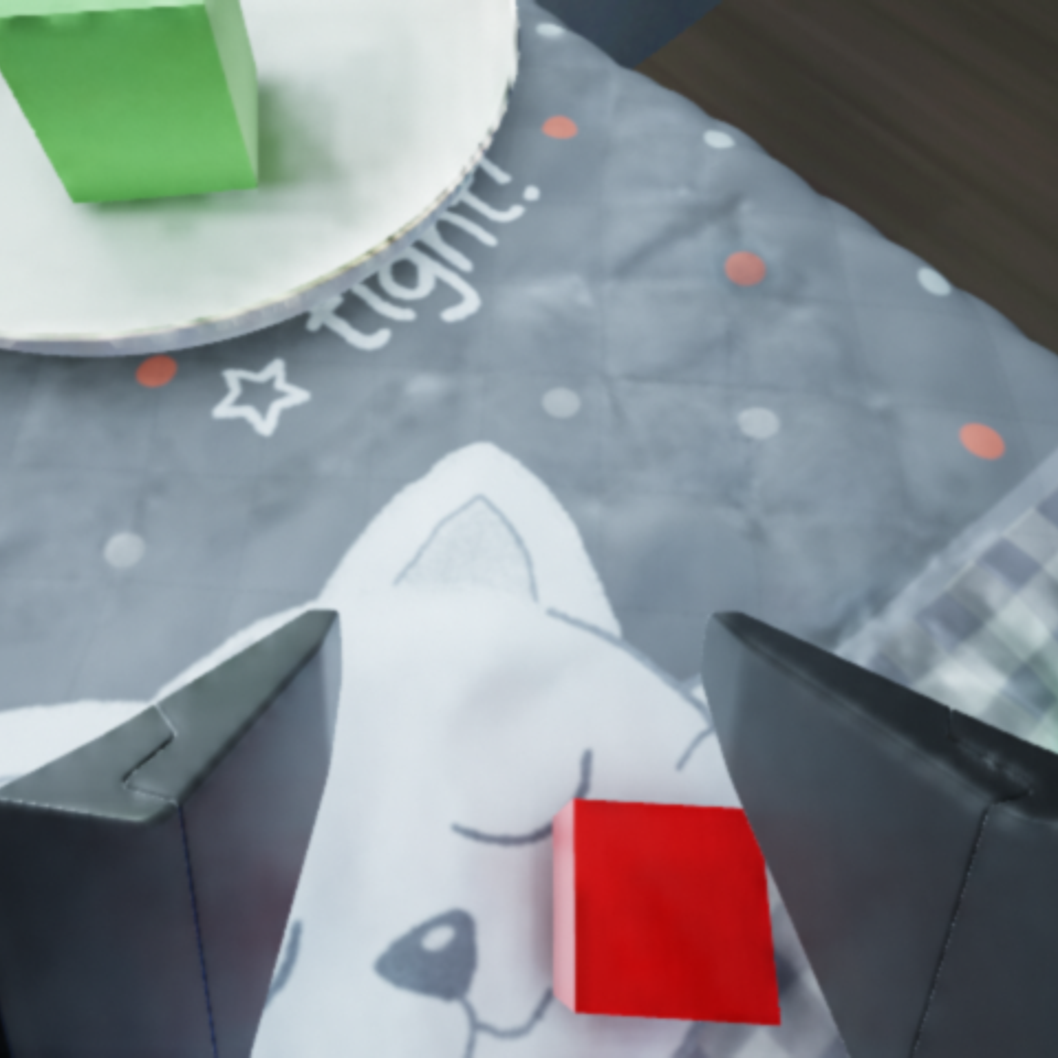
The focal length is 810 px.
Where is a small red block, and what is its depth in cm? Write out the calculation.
Pixel: (629, 909)
Opposite edges: (553, 911), (769, 911)
Size in pixels = 769 - 553 = 216 px
Real size ≈ 3.5 cm
Depth = focal length · real size / size in pixels = 810 · 3.5 / 216 = 13.1 cm
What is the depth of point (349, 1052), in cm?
13.7
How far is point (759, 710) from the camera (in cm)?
9.3
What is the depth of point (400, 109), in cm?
23.4
